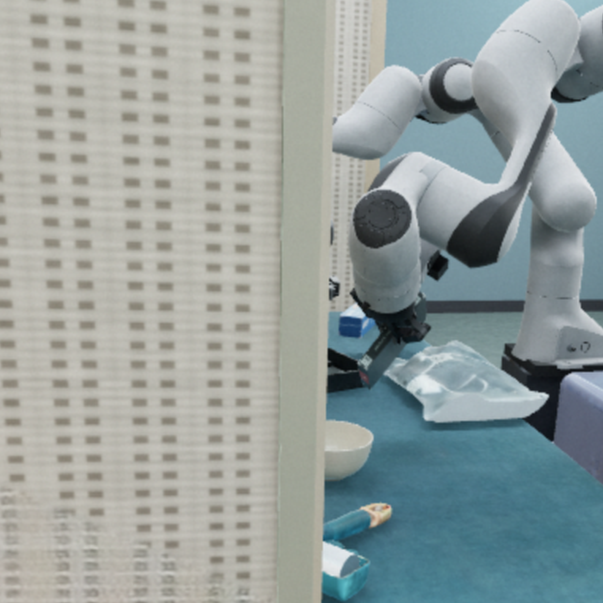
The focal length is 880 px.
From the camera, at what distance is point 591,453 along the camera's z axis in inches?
62.27

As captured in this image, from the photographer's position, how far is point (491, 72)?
3.745ft

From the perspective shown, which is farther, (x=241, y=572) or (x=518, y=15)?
(x=518, y=15)

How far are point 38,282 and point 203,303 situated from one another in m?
0.122

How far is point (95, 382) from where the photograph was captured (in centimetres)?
69.7

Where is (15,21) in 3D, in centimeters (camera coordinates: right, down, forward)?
(-19.8, -19.4, 63.4)

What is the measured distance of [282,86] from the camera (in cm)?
66.2

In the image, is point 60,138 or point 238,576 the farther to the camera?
point 238,576

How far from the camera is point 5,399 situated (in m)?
0.692

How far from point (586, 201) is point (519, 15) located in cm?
57.0

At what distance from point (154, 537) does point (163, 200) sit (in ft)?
0.915

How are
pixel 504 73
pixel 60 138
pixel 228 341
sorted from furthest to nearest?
1. pixel 504 73
2. pixel 228 341
3. pixel 60 138

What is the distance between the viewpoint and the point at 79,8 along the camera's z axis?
0.636 metres

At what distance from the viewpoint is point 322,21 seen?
647 mm

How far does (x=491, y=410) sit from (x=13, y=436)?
946 millimetres

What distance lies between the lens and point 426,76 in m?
1.705

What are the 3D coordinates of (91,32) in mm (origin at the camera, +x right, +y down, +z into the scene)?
(-148, -190, 640)
